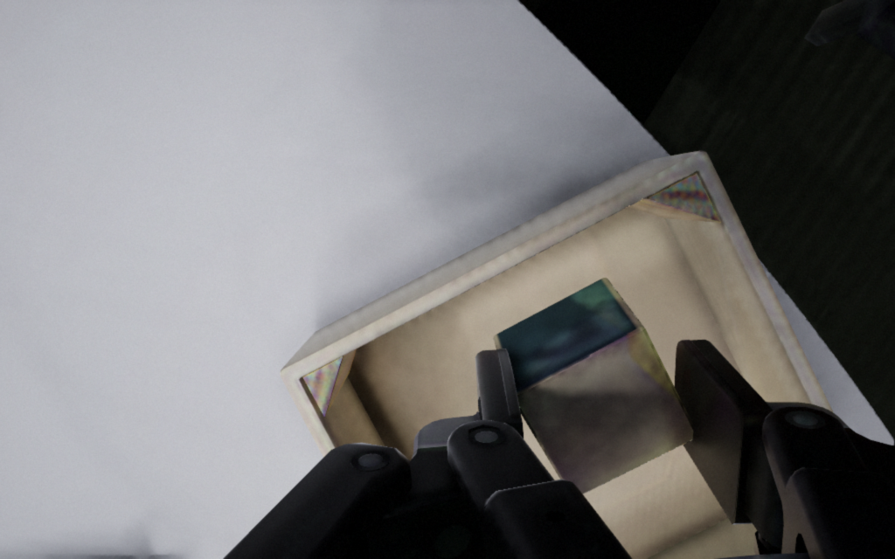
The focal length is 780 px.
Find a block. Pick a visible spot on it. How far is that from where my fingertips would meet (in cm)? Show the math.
Where the fingertips would meet: pixel (590, 383), depth ~ 17.1 cm
Block: pixel (596, 375), depth ~ 15.2 cm
Forward = object depth - fingertip depth = 15.2 - 17.1 = -1.9 cm
Right of the fingertips ~ -0.2 cm
Down from the fingertips ~ -0.4 cm
Distance = sqrt(forward**2 + right**2 + down**2) = sqrt((-1.9)**2 + (-0.2)**2 + (-0.4)**2) = 2.0 cm
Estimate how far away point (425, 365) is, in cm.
27.3
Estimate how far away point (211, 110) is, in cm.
26.9
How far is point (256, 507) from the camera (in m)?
0.28
